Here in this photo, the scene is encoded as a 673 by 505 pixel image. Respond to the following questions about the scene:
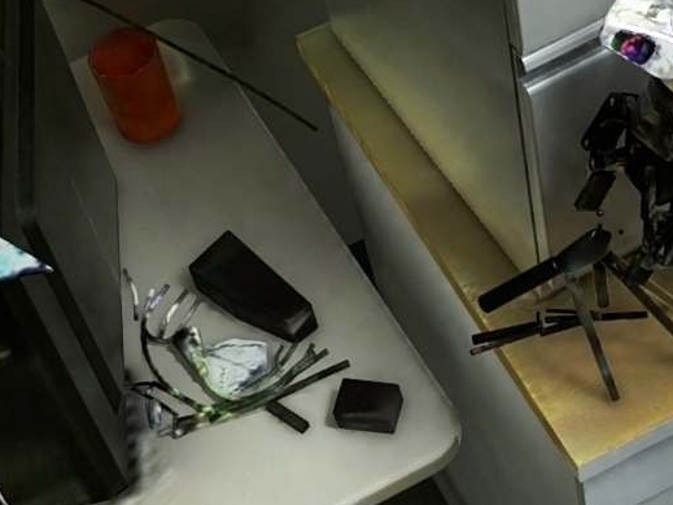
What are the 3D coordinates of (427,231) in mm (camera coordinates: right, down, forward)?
(91, -21, 1706)

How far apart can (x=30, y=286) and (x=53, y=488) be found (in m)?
0.294

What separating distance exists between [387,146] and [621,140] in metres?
0.374

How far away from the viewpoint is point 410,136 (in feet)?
5.869

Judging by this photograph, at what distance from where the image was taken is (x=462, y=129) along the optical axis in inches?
63.07

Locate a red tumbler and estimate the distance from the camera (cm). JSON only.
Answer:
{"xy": [135, 87], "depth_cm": 201.1}

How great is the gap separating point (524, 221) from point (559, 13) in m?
0.277

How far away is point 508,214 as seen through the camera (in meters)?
1.593

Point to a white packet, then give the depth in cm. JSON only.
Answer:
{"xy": [239, 358], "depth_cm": 185.5}

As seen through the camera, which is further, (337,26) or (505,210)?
(337,26)

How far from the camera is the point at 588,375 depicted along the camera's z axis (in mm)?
1566

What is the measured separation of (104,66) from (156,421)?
0.480 m

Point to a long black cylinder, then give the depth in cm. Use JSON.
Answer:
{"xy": [569, 256], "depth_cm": 138.6}

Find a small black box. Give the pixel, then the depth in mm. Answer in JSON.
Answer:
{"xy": [368, 400], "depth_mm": 1763}

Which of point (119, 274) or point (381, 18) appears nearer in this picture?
point (381, 18)

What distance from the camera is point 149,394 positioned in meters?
1.854

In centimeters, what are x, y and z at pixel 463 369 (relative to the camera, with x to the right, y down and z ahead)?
(14.2, 13.1, 190.9)

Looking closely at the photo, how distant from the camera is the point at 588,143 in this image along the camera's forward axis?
4.520ft

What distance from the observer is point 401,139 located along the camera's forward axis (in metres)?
1.789

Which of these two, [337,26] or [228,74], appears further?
[228,74]

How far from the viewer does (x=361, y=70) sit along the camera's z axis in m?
1.862
